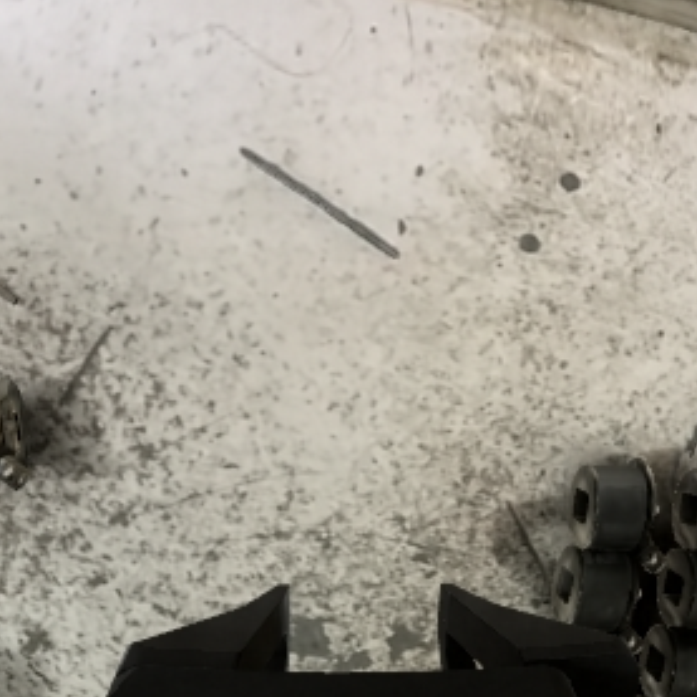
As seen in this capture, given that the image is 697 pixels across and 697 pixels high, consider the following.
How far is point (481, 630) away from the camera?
0.467 feet

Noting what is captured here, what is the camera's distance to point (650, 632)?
271 mm

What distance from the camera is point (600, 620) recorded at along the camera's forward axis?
250 mm

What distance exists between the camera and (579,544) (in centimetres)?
25.6

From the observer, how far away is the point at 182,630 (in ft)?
0.430

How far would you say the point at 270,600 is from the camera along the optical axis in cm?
16.5
